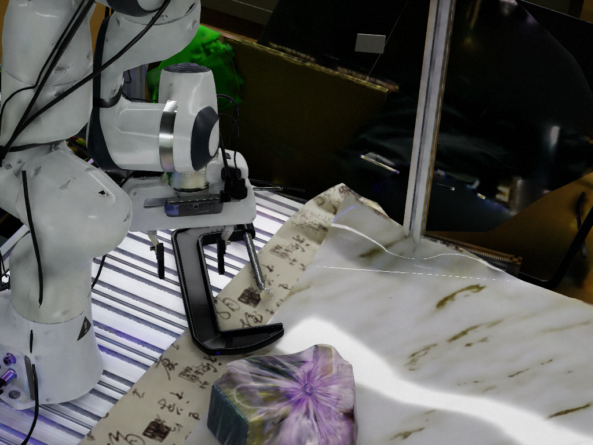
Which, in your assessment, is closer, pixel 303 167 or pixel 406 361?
pixel 406 361

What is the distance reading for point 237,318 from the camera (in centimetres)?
225.3

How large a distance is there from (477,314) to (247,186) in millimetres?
417

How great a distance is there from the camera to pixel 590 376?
2.225 m

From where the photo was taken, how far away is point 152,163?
207.2 centimetres

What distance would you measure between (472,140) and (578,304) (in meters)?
0.896

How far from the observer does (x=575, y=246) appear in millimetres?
3568

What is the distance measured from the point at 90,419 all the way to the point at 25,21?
632 mm

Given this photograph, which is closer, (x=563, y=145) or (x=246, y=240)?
(x=246, y=240)

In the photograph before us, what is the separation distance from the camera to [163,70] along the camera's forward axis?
84.01 inches

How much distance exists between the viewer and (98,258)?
233.7cm

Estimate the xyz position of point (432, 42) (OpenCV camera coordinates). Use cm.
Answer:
(19.6, -26.0, 212.4)

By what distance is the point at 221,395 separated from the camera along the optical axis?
201.0cm

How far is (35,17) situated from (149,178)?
1.754ft

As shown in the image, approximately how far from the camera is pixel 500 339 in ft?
7.439

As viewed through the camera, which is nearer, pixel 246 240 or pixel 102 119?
pixel 102 119

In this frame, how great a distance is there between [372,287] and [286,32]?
1163 millimetres

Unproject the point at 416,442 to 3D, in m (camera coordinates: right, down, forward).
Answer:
(0.171, 0.312, 2.096)

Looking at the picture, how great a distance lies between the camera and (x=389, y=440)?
2095 mm

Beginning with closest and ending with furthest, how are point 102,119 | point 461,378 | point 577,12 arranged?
point 102,119 < point 461,378 < point 577,12

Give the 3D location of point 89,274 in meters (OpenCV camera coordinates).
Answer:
(-0.280, 0.070, 1.992)

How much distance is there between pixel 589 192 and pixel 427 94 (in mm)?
1676

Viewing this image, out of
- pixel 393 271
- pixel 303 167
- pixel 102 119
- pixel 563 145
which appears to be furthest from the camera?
pixel 303 167
